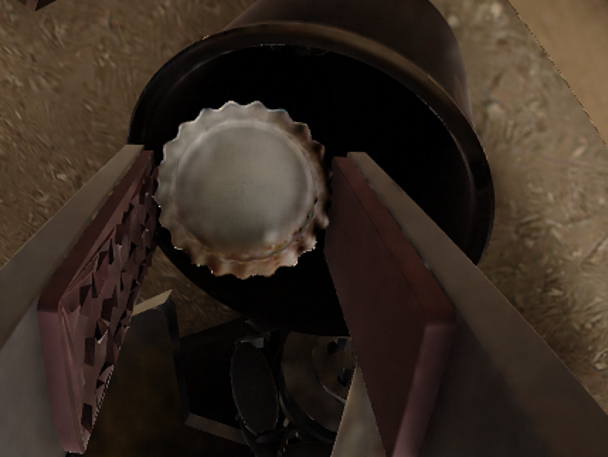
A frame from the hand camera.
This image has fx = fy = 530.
the metal bottle cap near (278, 205) camera depth = 9.8 centimeters
point (362, 310) depth (from camera) = 6.9 centimeters
depth excess of point (406, 158) over point (469, 348) = 23.1 centimeters
point (261, 162) depth (from camera) = 9.7 centimeters
measured depth of point (423, 168) = 26.5 centimeters
